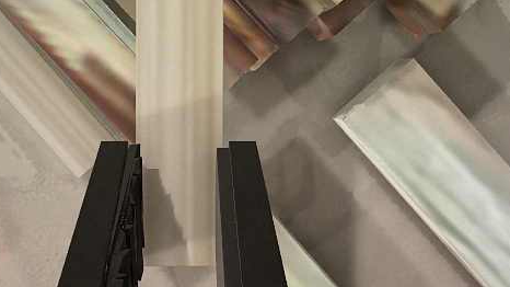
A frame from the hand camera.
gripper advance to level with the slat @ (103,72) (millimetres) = 51
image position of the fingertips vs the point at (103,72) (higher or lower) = lower
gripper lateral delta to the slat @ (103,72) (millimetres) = left 25
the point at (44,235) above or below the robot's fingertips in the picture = below
